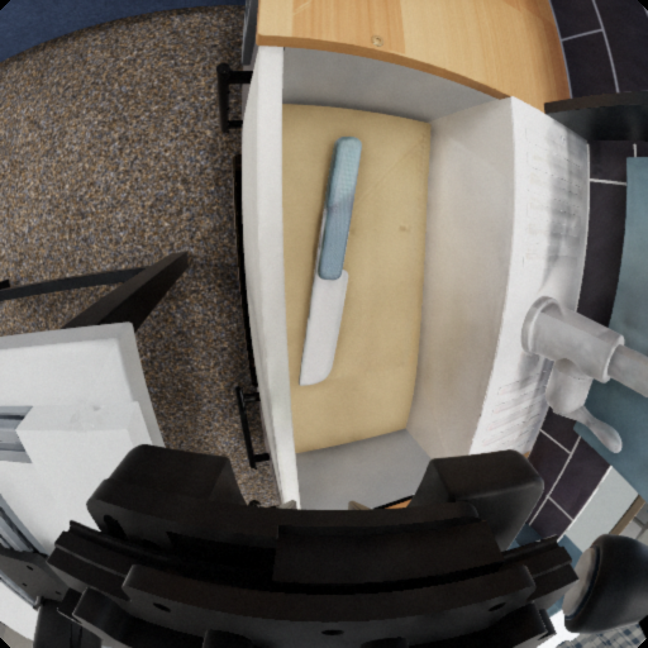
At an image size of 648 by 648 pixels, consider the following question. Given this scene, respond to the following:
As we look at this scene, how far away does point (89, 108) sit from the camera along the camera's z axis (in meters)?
0.41

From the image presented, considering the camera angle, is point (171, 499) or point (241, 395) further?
point (241, 395)

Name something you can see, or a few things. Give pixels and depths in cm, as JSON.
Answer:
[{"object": "faucet lever", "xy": [570, 389], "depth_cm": 16.7}, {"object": "knife", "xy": [322, 347], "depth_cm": 26.4}]

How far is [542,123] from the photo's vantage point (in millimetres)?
151

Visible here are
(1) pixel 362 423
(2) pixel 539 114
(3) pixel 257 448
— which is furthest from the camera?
(3) pixel 257 448

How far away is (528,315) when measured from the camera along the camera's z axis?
196mm

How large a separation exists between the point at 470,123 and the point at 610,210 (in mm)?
142

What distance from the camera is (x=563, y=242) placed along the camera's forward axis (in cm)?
18.9

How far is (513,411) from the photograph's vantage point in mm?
234

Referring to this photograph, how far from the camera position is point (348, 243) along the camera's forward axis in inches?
9.82

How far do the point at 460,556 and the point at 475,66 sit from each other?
222mm

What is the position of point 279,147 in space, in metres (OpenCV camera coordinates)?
(-0.021, -0.083, 0.129)

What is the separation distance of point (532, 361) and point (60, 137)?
0.89 meters

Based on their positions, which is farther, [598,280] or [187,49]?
[187,49]

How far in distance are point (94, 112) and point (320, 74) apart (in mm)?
637

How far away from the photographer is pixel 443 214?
9.37 inches

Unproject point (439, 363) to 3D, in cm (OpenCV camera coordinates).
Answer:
(10.6, 3.7, 27.0)

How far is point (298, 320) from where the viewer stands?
0.845 feet
